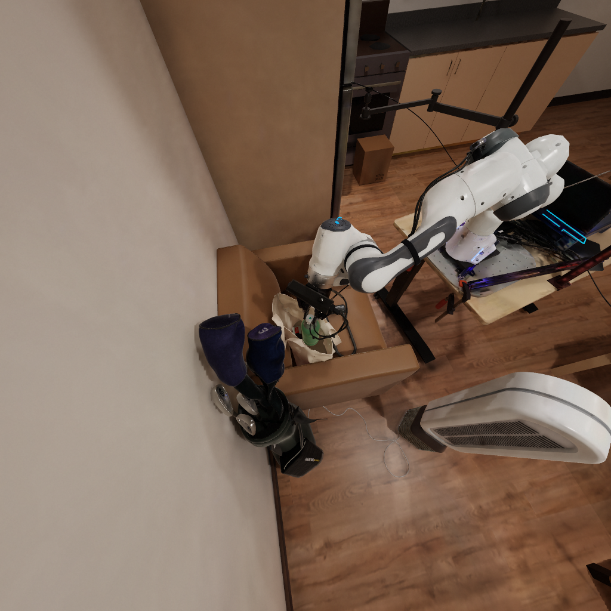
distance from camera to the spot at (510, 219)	22.5 inches
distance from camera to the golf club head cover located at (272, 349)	23.9 inches
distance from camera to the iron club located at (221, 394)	27.5 inches
